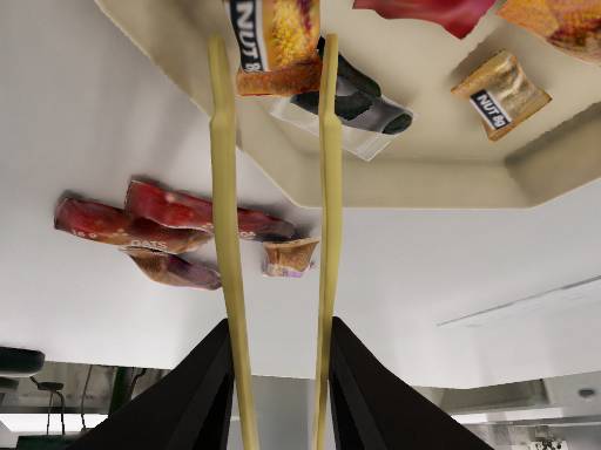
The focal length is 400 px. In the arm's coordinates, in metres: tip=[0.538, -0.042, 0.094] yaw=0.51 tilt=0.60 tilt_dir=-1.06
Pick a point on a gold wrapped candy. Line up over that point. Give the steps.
Gold wrapped candy: at (491, 88)
Where the gripper would land: (282, 112)
Gap right in the image ≈ 0.079 m
Gap up in the image ≈ 0.014 m
Image right, in the arm's axes = (cos(yaw), sin(yaw)) = (cos(0.51), sin(0.51)) = (0.873, 0.488)
Image up, in the arm's axes = (-sin(yaw), cos(yaw)) = (-0.488, 0.873)
Move = gap right × image right + gap up × image up = 0.079 × (0.873, 0.488) + 0.014 × (-0.488, 0.873) = (0.062, 0.051) m
New position = tip + move = (0.538, -0.042) + (0.062, 0.051) = (0.600, 0.009) m
Distance to move = √(0.062² + 0.051²) = 0.080 m
Lined up before the move (within 0.02 m)? 0.080 ≥ 0.02, so no
